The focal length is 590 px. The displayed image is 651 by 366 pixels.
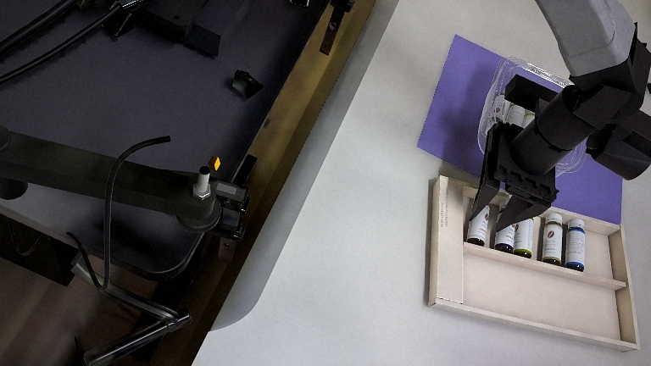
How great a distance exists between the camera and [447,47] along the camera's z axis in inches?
38.07

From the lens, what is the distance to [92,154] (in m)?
0.412

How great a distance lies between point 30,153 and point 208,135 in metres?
0.331

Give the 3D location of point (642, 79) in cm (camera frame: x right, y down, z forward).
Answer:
(31.3, -10.3, 58.2)

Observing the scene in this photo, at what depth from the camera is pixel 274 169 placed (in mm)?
1612

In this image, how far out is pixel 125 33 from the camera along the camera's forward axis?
29.32 inches

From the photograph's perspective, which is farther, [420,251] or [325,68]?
[325,68]

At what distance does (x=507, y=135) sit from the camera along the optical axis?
0.738 meters

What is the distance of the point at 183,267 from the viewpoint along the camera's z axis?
648 millimetres

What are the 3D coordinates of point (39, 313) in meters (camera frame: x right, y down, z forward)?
(-0.622, 0.283, 1.281)

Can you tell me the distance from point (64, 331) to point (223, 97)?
80.2 centimetres

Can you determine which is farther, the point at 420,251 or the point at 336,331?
the point at 420,251

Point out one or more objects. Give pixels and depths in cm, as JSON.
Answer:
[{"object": "white bottle", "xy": [552, 240], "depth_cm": 80.2}]

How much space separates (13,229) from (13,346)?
0.926ft

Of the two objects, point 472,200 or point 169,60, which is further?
point 472,200

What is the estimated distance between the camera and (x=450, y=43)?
974 millimetres

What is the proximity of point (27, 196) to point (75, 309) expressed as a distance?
76.6 cm

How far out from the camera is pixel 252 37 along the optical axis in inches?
32.34
